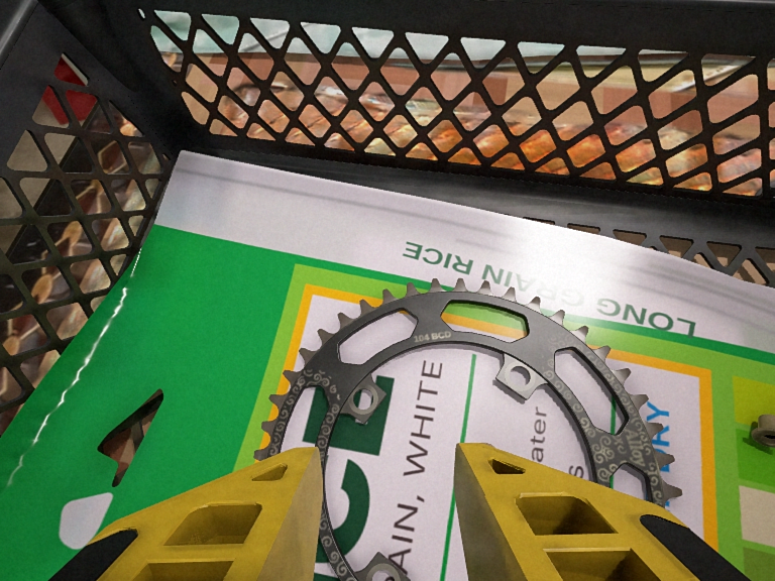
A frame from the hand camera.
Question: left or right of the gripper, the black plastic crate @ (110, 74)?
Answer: left

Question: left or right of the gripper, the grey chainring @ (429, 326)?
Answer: right

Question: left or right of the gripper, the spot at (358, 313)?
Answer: left

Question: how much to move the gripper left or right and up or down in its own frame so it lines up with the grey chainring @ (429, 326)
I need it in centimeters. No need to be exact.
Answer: 2 cm right / 3 cm down

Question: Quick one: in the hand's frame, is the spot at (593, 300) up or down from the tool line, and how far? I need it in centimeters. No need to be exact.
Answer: 2 cm down

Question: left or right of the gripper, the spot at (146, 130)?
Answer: left

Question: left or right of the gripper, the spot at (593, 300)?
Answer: right

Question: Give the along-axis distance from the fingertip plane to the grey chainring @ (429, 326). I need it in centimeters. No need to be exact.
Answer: about 11 cm

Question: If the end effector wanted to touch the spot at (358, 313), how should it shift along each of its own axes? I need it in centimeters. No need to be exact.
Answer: 1 cm left / 3 cm down / 12 cm forward

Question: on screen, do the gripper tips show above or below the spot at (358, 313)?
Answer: below

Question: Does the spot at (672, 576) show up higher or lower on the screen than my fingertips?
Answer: lower

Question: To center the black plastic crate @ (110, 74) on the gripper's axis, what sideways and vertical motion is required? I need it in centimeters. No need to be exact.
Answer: 13 cm left / 7 cm up

